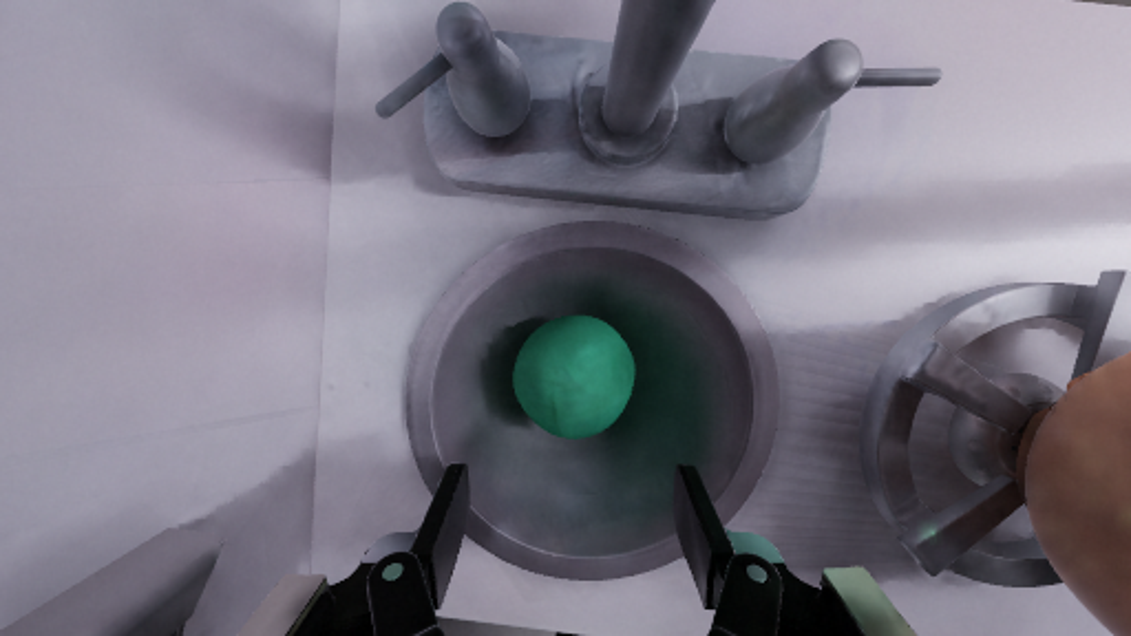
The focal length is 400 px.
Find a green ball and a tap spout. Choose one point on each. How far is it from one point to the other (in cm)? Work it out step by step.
Green ball: pixel (588, 367), depth ≈ 18.4 cm
Tap spout: pixel (654, 62), depth ≈ 9.8 cm
Difference across the image ≈ 8.5 cm
Depth difference = 18.4 − 9.8 = 8.6 cm
Total distance = √(difference across the image² + depth difference²) = √(8.5² + 8.6²) = 12.1 cm
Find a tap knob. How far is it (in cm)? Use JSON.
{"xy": [776, 104], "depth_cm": 12.3}
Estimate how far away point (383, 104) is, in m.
0.12
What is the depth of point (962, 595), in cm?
18.7
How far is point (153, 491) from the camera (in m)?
0.11
